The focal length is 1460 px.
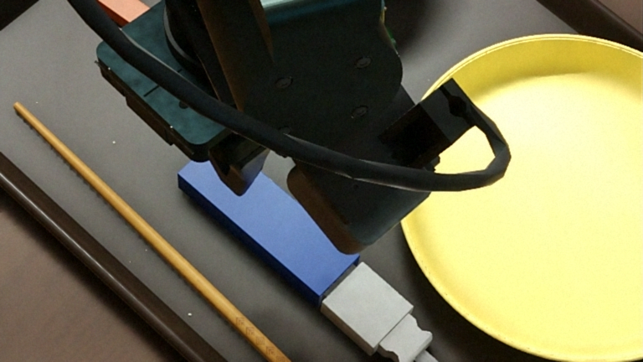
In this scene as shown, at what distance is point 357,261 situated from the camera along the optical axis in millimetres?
717

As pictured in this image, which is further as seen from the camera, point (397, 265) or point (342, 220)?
point (397, 265)

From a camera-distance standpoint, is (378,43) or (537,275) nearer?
(378,43)

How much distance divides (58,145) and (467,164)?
0.210 m

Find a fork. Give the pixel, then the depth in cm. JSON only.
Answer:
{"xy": [368, 321], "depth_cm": 70.3}

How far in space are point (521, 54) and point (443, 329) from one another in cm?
15.7

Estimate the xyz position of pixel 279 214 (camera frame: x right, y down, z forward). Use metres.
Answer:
(-0.021, 0.016, 0.721)

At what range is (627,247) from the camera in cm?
73.9

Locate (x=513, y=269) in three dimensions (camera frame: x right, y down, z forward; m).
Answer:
(0.096, 0.044, 0.730)

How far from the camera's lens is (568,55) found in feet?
2.545

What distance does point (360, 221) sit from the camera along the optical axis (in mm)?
547

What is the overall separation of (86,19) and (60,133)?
377mm

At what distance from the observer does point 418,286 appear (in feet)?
2.383

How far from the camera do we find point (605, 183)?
2.477ft

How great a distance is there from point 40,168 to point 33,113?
3.2cm

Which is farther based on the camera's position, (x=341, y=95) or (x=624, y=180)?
(x=624, y=180)

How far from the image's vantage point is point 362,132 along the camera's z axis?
1.796 feet

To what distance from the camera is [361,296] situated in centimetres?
70.8
